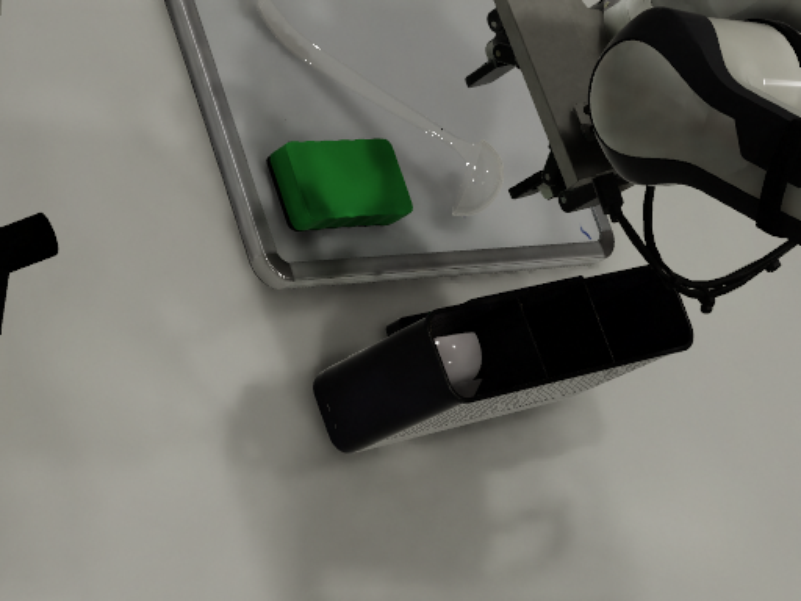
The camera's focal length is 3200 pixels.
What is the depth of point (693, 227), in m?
2.420
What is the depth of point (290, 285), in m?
2.074
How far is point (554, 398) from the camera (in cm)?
219.1
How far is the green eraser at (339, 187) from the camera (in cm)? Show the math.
True span: about 5.8 cm
Edges: (336, 141), (342, 226)
Span in the image = sqrt((342 - 336)^2 + (226 - 141)^2) = 85 px
Depth = focal length * true span / span in the image = 3200 * 5.8 / 85 = 218.4 cm
